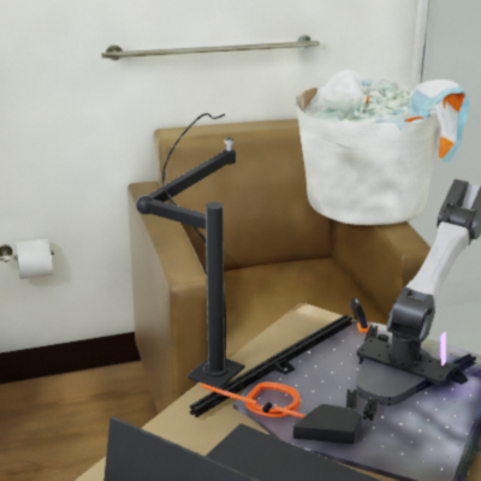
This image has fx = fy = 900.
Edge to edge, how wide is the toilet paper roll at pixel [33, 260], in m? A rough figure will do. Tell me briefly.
Best guess: 0.1 meters.
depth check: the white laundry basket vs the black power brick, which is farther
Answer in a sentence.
That would be the white laundry basket.
